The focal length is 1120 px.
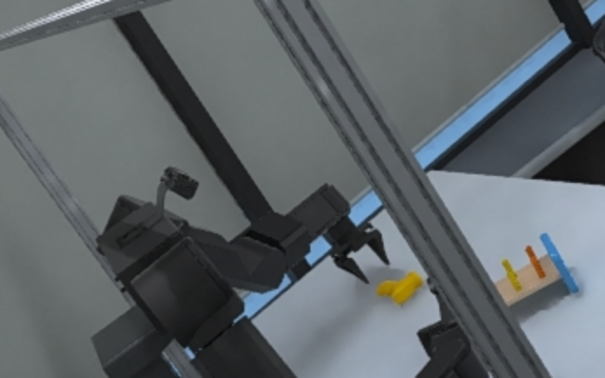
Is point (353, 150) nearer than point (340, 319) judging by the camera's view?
Yes

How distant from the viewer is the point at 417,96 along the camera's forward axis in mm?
3797

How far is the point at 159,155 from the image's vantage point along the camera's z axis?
340.4 centimetres

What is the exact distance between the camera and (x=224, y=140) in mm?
3432

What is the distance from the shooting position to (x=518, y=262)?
7.476 ft

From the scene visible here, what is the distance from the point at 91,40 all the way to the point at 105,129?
0.268m

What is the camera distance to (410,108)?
3.787 m

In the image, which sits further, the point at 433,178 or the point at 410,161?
the point at 433,178

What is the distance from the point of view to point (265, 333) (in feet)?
8.777

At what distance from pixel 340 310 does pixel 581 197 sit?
0.592m

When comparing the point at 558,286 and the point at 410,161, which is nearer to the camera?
the point at 410,161

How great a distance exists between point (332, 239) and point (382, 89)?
1384mm

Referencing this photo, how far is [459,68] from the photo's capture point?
386.7 cm

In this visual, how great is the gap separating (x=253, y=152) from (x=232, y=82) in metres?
0.231

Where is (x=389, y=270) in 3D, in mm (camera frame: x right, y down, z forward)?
(200, 188, 2587)

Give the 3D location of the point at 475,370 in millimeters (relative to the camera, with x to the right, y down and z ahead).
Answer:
(249, 261, 1637)

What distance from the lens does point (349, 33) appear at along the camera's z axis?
3672 mm

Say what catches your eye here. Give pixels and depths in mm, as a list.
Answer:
- peg bench (551, 260): 2095 mm
